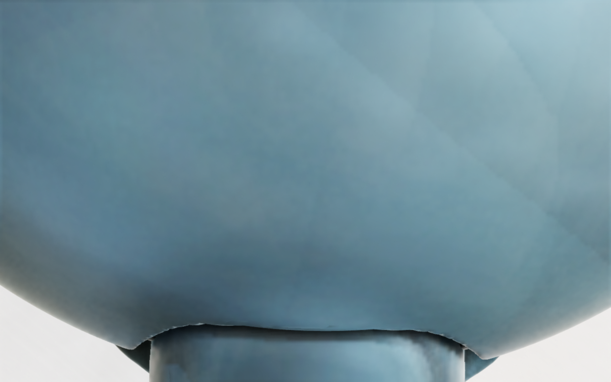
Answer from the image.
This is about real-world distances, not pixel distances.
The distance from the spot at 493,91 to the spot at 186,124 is 22 mm.
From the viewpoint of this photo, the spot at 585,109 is 47 mm away.
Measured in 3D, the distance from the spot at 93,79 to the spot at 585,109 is 36 mm.
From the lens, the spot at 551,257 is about 52 mm away.
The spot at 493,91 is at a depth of 46 mm.
